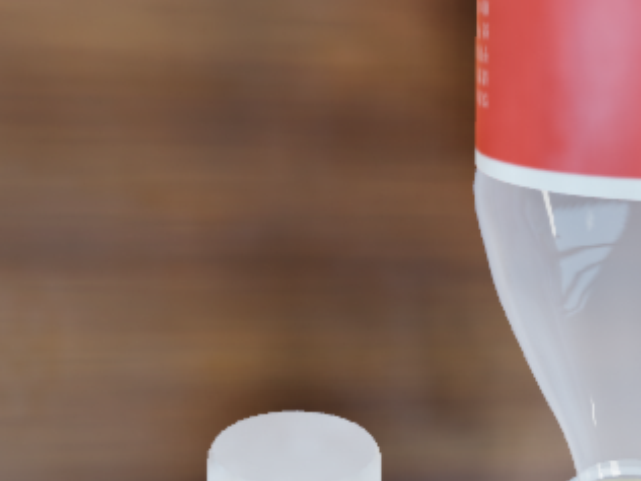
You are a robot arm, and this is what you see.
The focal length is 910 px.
What's the camera's distance to the spot at pixel (566, 13) (centimeters)? A rough figure will do. Digits only. 13
From the camera, how far is the spot at pixel (497, 25) (centimeters)? A rough figure will do. Digits only. 14
Is the spot at pixel (214, 453) less than 10cm out from the lens? No
Tell me the distance from the camera to the spot at pixel (558, 5). In centimeters, please. A rough figure will do. Digits only. 13
In this picture, how far from the camera is the spot at pixel (238, 463) (centimeters)? A rough figure will do. Digits only. 15
How far away does the spot at pixel (295, 437) sit from the point where this was shot (centimeters)? A rough figure will do. Digits only. 16
So how far away from us is the spot at pixel (534, 145) in this picture (centimeters)? A rough figure will do. Digits only. 14
